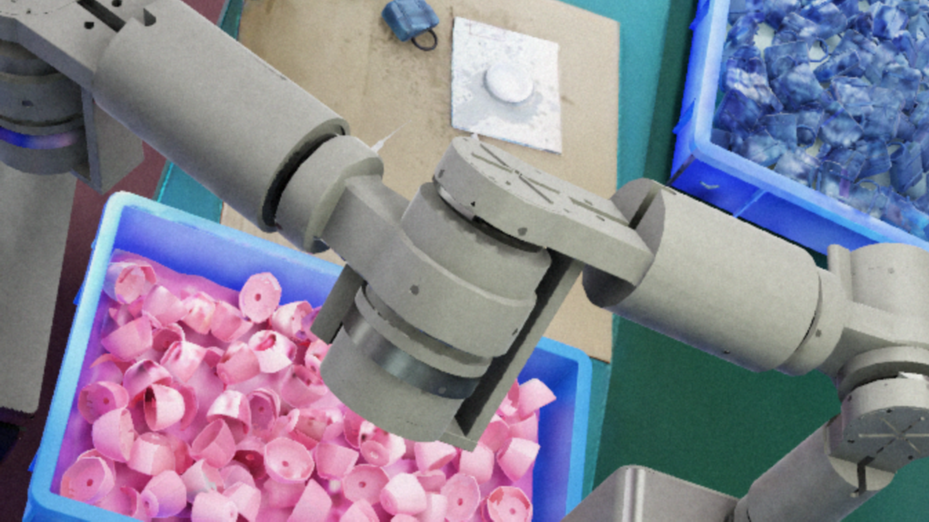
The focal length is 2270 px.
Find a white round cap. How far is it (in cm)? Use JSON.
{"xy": [504, 75], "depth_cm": 199.7}
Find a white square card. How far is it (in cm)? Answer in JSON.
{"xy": [543, 105], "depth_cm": 201.0}
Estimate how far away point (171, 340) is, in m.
1.663
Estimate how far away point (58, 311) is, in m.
2.513
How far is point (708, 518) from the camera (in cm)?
136.5
